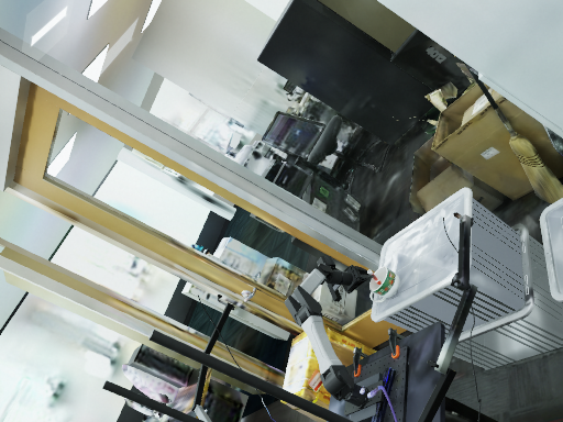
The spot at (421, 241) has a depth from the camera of 2.18 m.
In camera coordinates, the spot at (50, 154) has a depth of 2.62 m.
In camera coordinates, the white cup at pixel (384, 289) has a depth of 2.10 m.
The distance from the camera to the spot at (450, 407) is 1.74 m.
